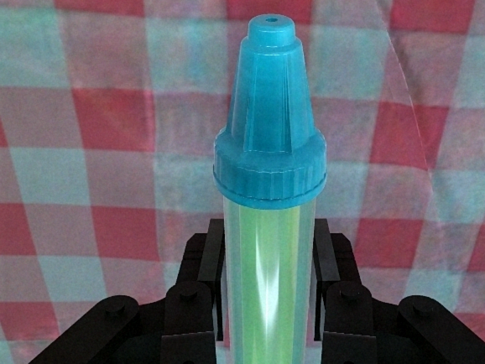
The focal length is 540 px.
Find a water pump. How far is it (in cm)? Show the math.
Position in the image: (259, 180)
Edges: (217, 189), (323, 189)
Span in the image = 323 - 217 = 106 px
Physical span ≈ 2.8 cm
Distance = focal length * physical span / span in the image = 540 * 2.8 / 106 = 14.3 cm
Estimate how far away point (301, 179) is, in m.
0.136
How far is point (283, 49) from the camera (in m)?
0.124
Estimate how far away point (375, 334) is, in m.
0.139
